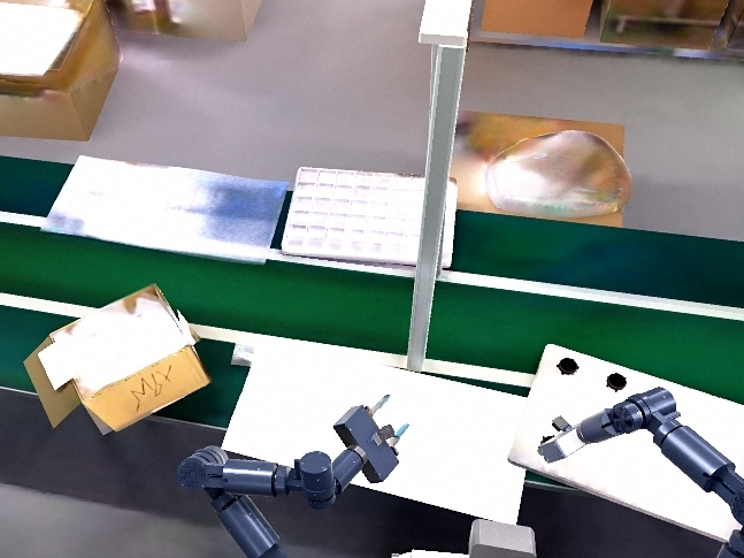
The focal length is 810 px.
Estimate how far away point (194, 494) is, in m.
2.65
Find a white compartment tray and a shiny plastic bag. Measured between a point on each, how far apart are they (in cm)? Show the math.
White compartment tray: pixel (384, 214), depth ~ 235.4 cm
Shiny plastic bag: pixel (576, 157), depth ~ 252.5 cm
Difference in the image plane ~ 65.7 cm
Depth difference = 252.5 - 235.4 = 17.1 cm
Distance = sqrt(difference in the image plane**2 + depth difference**2) = sqrt(65.7**2 + 17.1**2) = 67.9 cm
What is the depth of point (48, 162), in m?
2.62
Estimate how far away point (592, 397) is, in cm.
197.6
